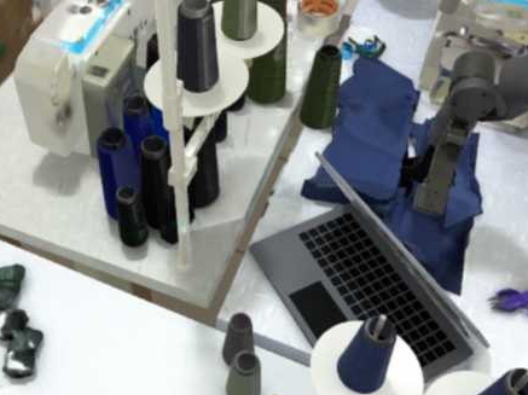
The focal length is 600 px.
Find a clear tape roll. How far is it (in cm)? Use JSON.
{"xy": [306, 6], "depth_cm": 130.1}
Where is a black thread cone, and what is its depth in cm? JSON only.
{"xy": [193, 9], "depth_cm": 69.6}
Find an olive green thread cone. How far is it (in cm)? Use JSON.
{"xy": [325, 102], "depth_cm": 110.6}
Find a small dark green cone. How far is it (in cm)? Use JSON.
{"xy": [131, 230], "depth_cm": 91.9}
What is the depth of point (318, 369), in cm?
68.6
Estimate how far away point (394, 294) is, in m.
0.948
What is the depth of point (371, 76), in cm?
124.3
